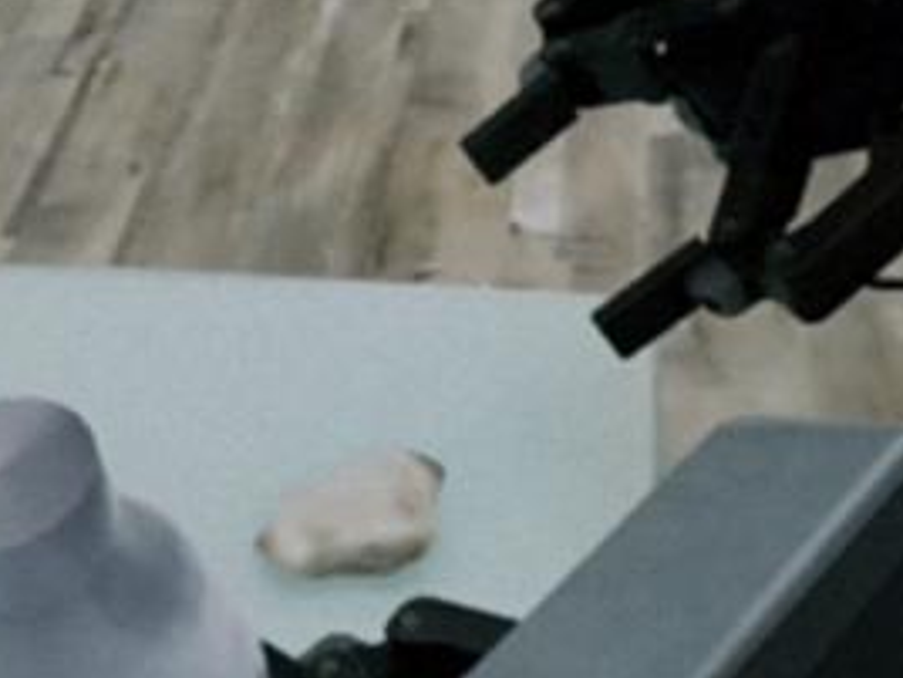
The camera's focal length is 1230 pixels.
[request] Is the white paper scrap at (321, 541) more than 2.6 cm wide, edge to edge?
[reply] yes
